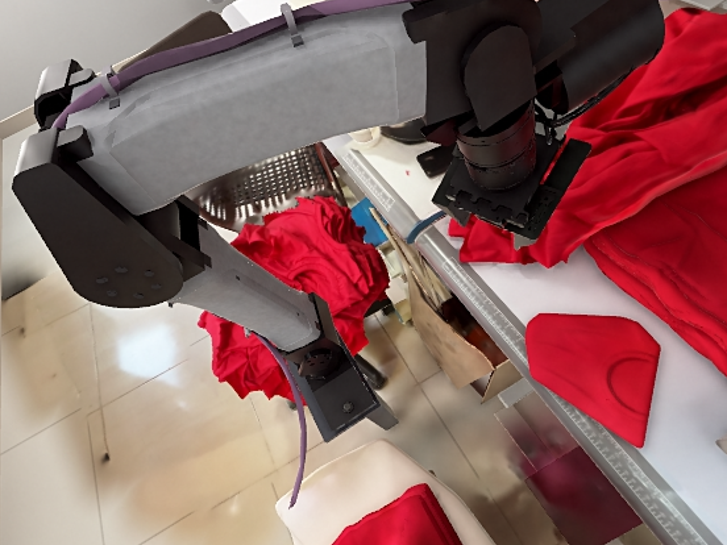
Q: Length of the straight line joining the cream cushioned seat at 390,469 and the red fabric at 565,362? Give it in inches.
A: About 16.5 inches, straight-line.
Q: Depth reading at the cream cushioned seat at 390,469? Give it in inches.
A: 28.7 inches, roughly.
Q: Check whether the distance from the camera to the surface at 278,107 is below 10 inches. Return a boolean.
A: true
Q: Estimate the distance between the camera and the red fabric at 565,362. Give it in inches.
A: The depth is 20.2 inches.
